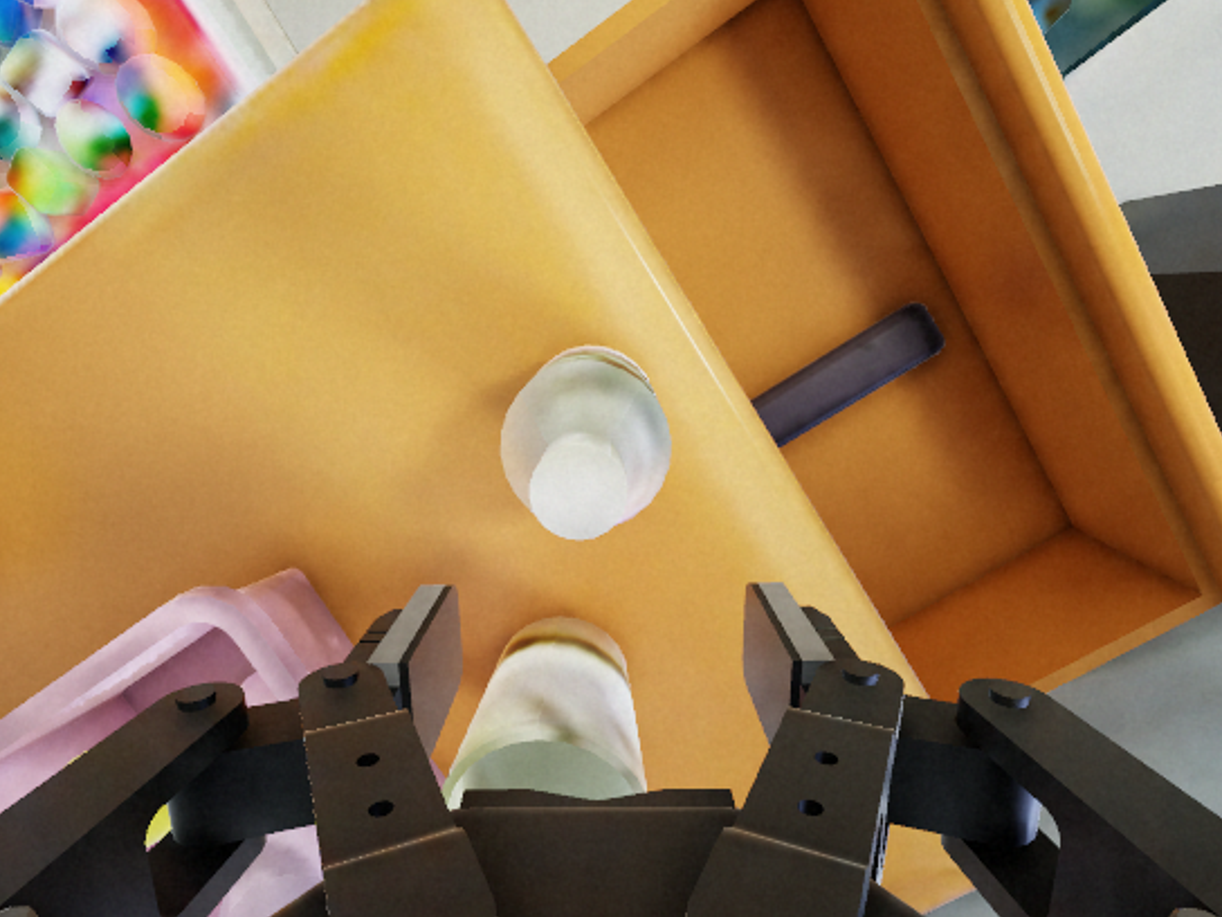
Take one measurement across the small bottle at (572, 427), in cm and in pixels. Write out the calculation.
Physical size ≈ 5.5 cm
Endpoints: (528, 382), (648, 503)
Size in the image = √((648 − 528)² + (503 − 382)²) = 170 px
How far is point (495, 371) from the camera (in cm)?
33.3
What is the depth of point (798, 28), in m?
0.46
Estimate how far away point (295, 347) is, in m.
0.33
